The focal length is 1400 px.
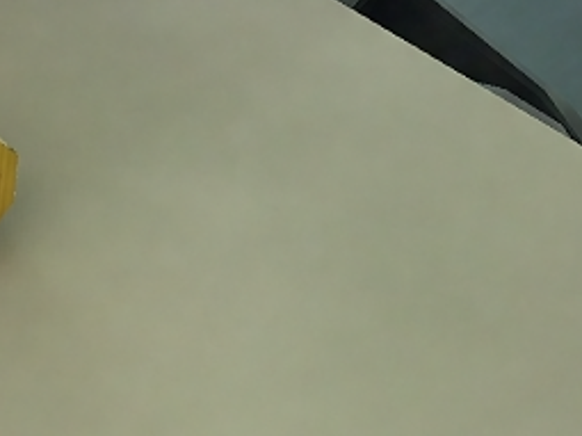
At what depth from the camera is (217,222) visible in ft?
0.76

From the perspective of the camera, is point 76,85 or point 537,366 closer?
point 537,366

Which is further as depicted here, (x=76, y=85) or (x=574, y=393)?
(x=76, y=85)

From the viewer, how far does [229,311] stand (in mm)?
217

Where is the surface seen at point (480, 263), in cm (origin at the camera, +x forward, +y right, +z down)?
(23.8, 3.2, 0.8)

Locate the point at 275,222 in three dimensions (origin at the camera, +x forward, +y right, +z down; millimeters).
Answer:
(236, -3, 1)

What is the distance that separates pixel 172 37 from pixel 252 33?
0.02m

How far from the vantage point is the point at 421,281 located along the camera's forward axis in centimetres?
23.2

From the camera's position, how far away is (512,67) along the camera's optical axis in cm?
41.1

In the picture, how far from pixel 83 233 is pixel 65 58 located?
0.05 meters

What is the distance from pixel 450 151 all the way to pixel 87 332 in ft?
0.28

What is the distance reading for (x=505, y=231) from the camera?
24.6cm

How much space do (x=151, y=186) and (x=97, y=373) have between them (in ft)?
0.15

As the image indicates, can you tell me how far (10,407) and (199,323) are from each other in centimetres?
3.4

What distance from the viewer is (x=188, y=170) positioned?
0.793 ft

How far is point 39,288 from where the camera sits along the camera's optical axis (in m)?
0.21

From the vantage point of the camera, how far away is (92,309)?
21.1 cm

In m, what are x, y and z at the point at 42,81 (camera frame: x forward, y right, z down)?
(0.253, -0.045, -0.025)

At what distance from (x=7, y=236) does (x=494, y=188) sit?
0.292 ft

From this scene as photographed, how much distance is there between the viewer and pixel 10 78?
9.89 inches
